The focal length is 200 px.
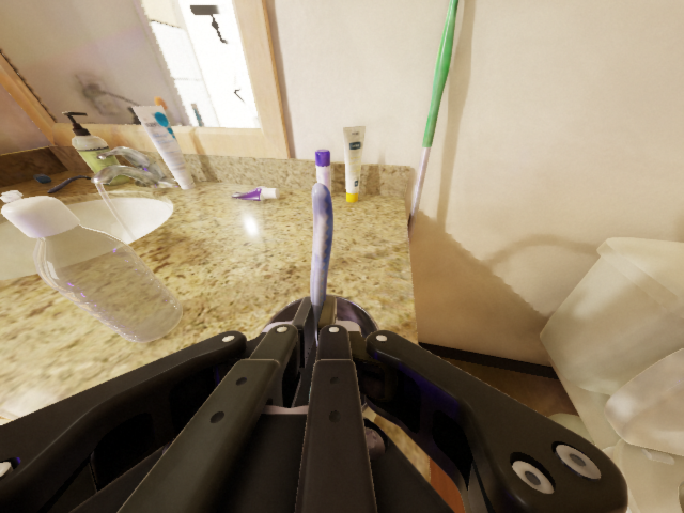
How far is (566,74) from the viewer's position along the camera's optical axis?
352mm

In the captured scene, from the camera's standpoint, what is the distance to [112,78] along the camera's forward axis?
0.504 metres

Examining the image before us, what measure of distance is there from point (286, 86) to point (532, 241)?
2.466ft

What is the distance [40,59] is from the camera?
0.509 meters

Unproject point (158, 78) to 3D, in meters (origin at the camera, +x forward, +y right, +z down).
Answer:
(0.483, -0.448, -0.435)

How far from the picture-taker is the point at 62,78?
0.529 m

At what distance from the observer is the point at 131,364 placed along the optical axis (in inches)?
8.38

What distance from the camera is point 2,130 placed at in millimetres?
587

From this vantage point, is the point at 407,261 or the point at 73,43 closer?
the point at 407,261

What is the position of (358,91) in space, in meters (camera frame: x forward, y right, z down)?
(0.424, 0.036, -0.355)

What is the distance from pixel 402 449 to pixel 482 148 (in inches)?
22.01

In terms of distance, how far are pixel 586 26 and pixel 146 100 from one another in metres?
0.931

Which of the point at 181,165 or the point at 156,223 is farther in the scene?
the point at 156,223

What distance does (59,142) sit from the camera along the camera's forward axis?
646mm

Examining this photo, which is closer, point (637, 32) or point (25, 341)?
point (25, 341)

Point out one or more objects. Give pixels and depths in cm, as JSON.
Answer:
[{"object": "white tube", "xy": [148, 115], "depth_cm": 46.7}, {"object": "clear plastic bottle", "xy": [65, 265], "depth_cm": 15.7}, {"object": "long pole", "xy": [440, 60], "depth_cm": 33.9}, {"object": "faucet", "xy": [149, 179], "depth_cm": 56.1}, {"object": "toothbrush", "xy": [325, 217], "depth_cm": 8.5}]

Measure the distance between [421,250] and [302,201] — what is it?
40.8cm

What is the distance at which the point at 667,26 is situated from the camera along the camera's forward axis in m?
0.302
